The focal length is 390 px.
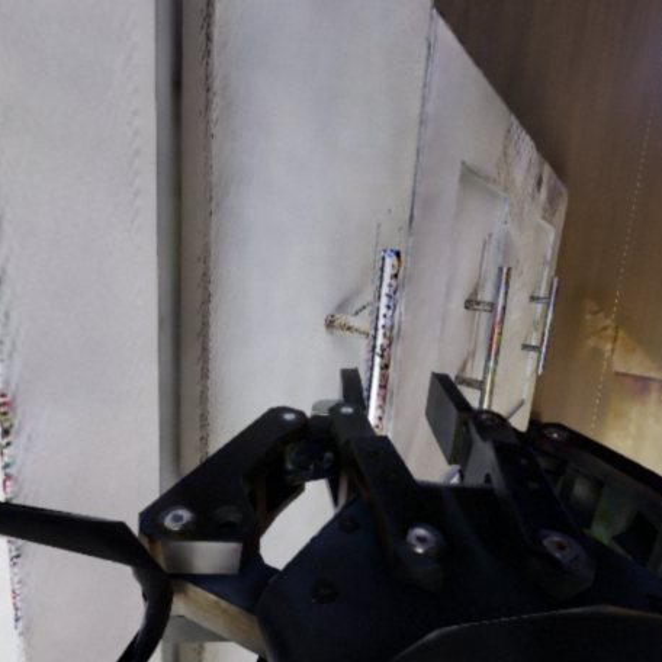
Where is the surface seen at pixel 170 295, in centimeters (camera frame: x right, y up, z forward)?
(-6.3, 1.4, 15.0)

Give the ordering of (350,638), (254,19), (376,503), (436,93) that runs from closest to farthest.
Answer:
1. (350,638)
2. (376,503)
3. (254,19)
4. (436,93)

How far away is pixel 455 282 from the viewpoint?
34.6 cm

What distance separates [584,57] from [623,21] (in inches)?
2.74

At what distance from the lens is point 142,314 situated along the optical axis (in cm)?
10.6

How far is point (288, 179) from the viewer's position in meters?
0.160

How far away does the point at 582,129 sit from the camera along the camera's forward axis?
766 mm

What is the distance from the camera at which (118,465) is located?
0.351 feet

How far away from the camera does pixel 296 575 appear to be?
2.73 inches

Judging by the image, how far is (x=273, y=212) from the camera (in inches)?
6.16

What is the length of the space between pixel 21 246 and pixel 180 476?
114 mm

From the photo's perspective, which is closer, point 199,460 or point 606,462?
point 606,462

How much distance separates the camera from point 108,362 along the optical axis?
0.101 metres

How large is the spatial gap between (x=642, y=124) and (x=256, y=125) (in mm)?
868

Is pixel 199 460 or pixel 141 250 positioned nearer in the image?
pixel 141 250

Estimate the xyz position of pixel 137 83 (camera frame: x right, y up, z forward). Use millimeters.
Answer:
(-48, 61, 96)

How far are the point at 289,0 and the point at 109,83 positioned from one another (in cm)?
9.2
